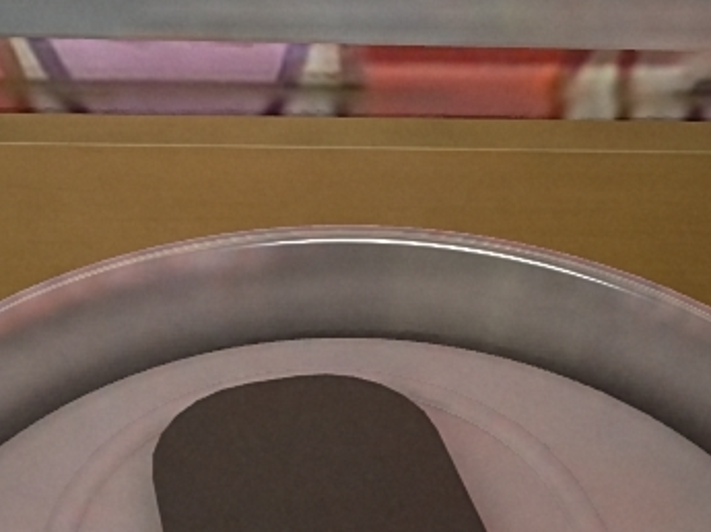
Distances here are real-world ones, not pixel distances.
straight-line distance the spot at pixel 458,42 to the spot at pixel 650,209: 2.0 in.
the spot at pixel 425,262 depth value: 2.9 in.
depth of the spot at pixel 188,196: 9.1 in.
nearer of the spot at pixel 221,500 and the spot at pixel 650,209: The spot at pixel 221,500.
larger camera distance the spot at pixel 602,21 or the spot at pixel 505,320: The spot at pixel 602,21.
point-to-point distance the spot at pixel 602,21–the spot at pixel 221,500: 6.3 in.
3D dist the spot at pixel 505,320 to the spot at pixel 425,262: 0.2 in.
